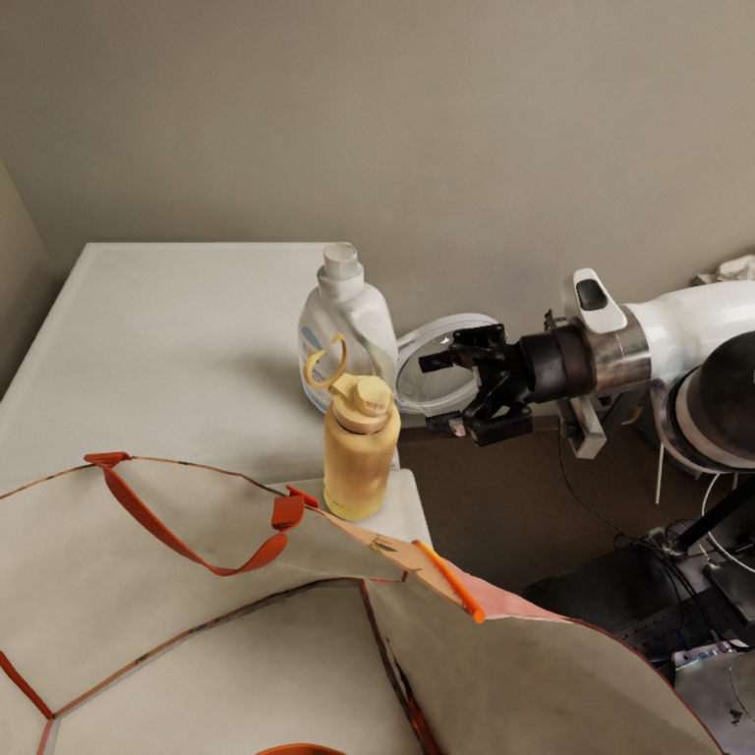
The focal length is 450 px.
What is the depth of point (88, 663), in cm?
46.8
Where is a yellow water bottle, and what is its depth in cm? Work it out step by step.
Position in the image: (347, 490)
Endpoints: (324, 459), (391, 463)
Apparent size = sqrt((391 - 324)^2 + (463 - 459)^2) = 67 px
True size: about 8.5 cm
Distance = focal length * true size / apparent size = 450 * 8.5 / 67 = 57.1 cm
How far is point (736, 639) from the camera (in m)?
0.877
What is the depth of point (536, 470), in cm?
211.2
